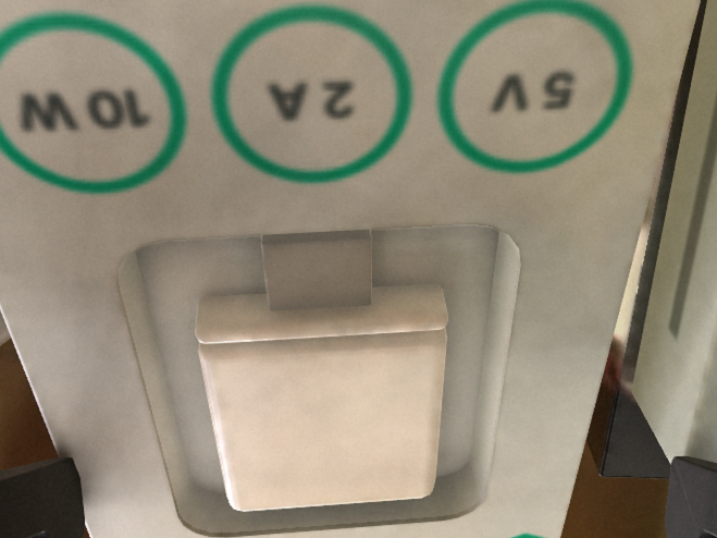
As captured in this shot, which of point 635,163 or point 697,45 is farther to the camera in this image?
point 697,45

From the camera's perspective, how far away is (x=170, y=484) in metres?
0.151

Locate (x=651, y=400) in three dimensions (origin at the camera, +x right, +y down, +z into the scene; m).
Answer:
(0.056, 0.025, 0.162)

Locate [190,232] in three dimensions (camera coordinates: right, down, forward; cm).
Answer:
(-2.2, -0.5, 11.5)

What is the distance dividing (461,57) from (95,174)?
0.047 m

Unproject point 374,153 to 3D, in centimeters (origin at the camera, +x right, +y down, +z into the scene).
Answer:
(0.2, -1.5, 10.9)

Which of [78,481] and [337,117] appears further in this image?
[78,481]

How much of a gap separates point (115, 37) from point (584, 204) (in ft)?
0.208

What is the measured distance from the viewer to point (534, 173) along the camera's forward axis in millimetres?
113

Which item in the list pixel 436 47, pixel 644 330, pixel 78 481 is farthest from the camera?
pixel 644 330

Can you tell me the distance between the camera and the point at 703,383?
0.460ft

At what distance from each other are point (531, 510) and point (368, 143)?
0.294ft

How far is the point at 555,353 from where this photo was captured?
135 millimetres

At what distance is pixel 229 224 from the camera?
114 millimetres

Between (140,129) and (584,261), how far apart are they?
6.4 centimetres

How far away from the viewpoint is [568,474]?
0.157 metres

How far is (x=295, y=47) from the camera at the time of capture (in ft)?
0.324

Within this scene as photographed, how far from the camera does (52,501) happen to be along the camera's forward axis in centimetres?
13.4

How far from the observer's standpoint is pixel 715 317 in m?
0.136

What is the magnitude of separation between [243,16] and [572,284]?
0.202 ft

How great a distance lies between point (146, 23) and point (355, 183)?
3.2 centimetres

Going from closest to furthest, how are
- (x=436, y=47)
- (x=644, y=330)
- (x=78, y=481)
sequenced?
1. (x=436, y=47)
2. (x=78, y=481)
3. (x=644, y=330)
